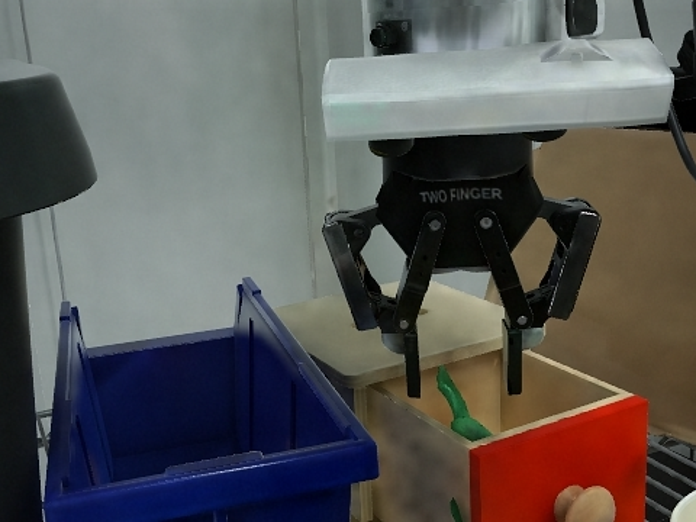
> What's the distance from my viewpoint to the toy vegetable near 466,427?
0.44 m
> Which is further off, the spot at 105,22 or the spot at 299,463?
The spot at 105,22
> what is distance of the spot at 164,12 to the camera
1.23 m
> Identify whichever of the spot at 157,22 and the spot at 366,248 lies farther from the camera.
The spot at 366,248
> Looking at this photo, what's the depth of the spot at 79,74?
1.19 m
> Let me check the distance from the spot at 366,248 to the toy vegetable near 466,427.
1.03 m
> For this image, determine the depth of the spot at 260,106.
1.32 m
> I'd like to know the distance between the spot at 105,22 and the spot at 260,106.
0.26 m
